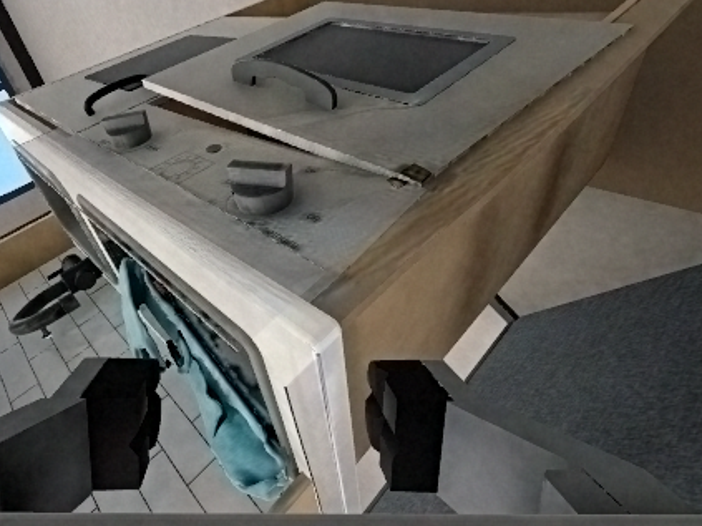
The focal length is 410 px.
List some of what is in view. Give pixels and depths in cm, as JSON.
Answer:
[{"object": "light blue cloth", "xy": [241, 433], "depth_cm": 32.2}, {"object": "gray stove knob", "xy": [256, 194], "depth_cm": 23.0}, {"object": "oven door", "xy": [417, 78], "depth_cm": 35.9}]

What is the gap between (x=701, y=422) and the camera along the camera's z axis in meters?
0.526

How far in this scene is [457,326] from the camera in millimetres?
479

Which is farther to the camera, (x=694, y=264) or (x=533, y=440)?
(x=694, y=264)

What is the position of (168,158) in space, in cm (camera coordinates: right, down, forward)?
(-15.4, -8.7, 30.4)

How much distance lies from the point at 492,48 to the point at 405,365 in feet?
1.253

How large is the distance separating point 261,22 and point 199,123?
0.385 meters

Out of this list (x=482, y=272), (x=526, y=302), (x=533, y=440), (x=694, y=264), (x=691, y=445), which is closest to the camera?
(x=533, y=440)

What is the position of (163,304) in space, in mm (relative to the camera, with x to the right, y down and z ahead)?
(-150, 31, 294)

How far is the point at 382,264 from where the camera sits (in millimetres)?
207

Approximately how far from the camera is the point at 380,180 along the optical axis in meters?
0.260

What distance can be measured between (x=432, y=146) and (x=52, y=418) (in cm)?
26.0

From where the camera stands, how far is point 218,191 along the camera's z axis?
0.262 meters

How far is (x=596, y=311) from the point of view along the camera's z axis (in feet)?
2.820

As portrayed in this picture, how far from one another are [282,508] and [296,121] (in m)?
0.288

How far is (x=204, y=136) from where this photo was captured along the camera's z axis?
327mm

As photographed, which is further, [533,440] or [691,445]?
[691,445]

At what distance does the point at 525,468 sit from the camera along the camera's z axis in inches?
2.68
